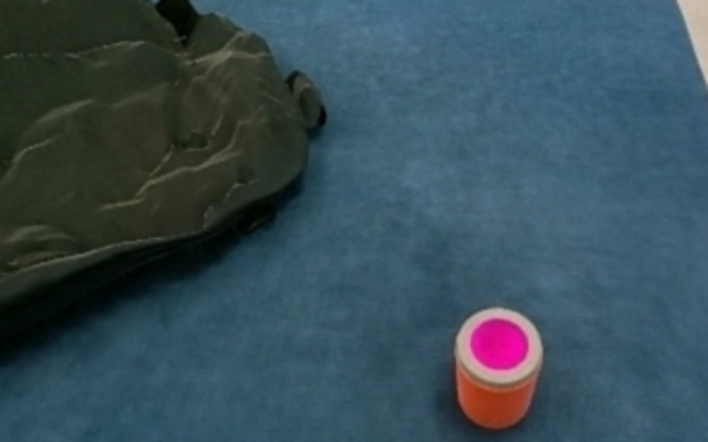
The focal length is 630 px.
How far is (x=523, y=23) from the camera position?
615 millimetres

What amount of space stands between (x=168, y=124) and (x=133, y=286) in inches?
5.48

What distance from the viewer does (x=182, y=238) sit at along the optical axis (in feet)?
1.356

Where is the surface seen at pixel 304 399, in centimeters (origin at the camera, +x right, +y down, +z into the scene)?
(-2.6, 10.0, 37.5)

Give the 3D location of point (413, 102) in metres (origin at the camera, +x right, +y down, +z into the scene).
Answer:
(0.053, -0.104, 0.546)

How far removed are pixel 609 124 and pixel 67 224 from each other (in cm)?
40.9

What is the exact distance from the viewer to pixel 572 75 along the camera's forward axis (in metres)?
0.551

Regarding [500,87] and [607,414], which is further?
[500,87]

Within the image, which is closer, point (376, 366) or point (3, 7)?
point (376, 366)

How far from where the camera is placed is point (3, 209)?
1.505 feet

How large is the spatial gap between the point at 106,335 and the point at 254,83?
216 millimetres

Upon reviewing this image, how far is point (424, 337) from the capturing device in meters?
0.391

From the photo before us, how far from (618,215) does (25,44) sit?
522 millimetres

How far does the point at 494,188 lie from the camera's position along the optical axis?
1.531ft

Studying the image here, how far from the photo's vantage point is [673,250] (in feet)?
1.344

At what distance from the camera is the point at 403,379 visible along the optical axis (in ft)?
1.230

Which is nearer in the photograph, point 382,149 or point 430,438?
point 430,438
